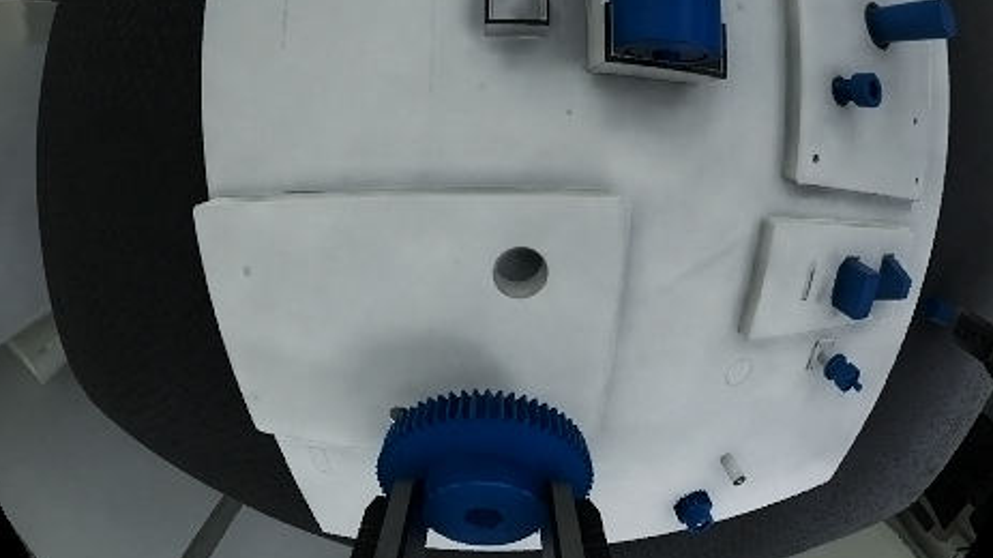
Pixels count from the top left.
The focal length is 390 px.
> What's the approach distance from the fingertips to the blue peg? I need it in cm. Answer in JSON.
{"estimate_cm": 5.1}
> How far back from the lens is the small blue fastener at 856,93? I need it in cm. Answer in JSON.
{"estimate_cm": 8.8}
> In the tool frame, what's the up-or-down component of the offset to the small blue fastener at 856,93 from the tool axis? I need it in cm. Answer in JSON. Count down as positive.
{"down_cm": -12.1}
